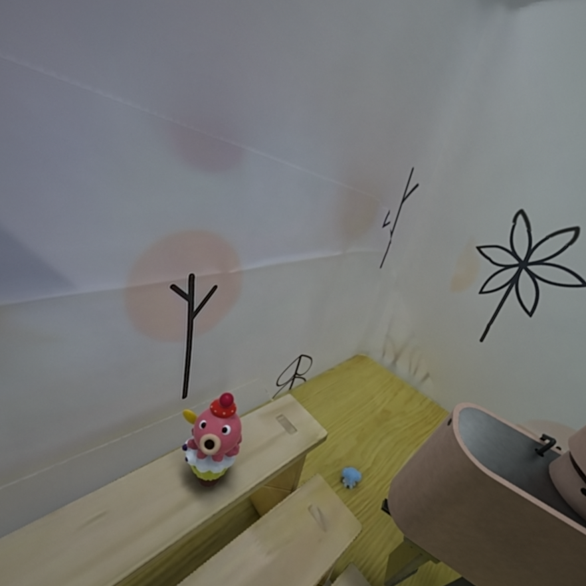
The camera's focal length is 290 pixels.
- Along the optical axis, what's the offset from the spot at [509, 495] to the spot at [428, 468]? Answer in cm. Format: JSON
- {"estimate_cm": 3}
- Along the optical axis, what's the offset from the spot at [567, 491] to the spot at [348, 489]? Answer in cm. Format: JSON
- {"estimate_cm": 24}
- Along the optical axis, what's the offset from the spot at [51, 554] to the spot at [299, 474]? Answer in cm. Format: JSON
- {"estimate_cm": 10}
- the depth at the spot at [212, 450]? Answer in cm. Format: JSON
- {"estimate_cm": 18}
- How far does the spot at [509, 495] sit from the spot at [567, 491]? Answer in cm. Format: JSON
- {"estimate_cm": 3}
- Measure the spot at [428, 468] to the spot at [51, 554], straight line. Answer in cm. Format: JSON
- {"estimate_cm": 23}
